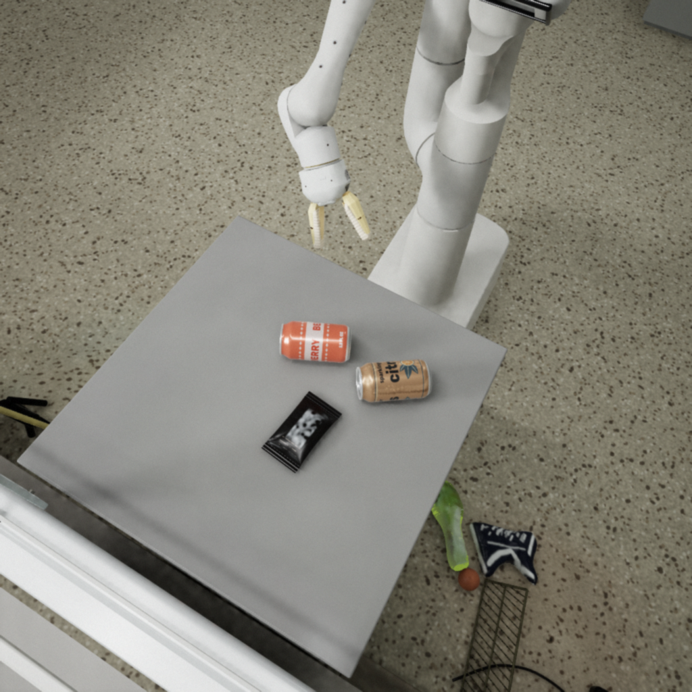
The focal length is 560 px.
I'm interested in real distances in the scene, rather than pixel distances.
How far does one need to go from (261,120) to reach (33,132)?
3.164 feet

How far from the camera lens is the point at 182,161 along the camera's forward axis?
2374 mm

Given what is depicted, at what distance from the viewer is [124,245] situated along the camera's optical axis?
84.19 inches

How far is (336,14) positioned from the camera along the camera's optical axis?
3.347 feet

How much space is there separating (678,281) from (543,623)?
4.742 ft

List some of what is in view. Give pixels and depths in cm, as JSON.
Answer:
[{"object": "orange can", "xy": [391, 380], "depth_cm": 89.7}, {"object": "small black snack packet", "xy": [303, 417], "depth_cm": 90.1}, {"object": "wire rack", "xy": [479, 607], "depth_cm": 159.2}, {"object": "green container", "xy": [457, 557], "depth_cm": 162.1}, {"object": "red drink can", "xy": [323, 347], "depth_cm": 92.4}]

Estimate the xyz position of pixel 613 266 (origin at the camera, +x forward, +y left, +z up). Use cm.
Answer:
(225.6, -107.2, 31.8)

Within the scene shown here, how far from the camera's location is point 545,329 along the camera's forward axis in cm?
208.5

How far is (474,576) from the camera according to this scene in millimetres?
1590

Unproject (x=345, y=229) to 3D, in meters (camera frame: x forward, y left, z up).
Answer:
(2.253, 0.001, 0.467)

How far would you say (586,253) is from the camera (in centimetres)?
228.0

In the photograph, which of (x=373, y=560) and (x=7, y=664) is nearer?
(x=7, y=664)

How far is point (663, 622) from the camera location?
161.9cm

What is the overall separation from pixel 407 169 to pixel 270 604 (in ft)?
6.684

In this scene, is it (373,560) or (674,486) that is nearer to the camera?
(373,560)

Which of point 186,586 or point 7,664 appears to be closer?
point 7,664

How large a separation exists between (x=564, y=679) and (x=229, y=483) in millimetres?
1239

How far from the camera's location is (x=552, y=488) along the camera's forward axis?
1.791m
